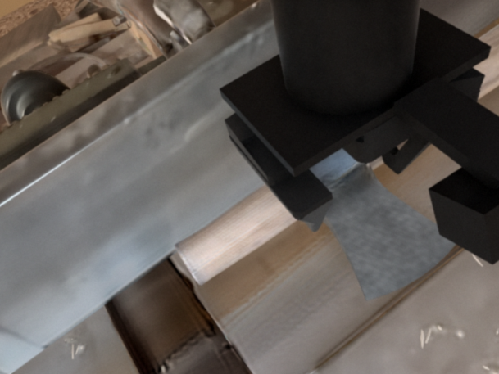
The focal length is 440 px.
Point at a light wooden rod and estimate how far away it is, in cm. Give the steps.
Location: (198, 250)
Opposite edges: (222, 214), (248, 253)
Apparent span = √((248 − 222)² + (253 − 214)²) = 47 px
True span ≈ 3.1 cm
Distance = focal length × true span / apparent span = 440 × 3.1 / 47 = 29.0 cm
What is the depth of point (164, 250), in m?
0.305
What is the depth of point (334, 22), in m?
0.153
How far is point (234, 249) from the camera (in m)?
0.286
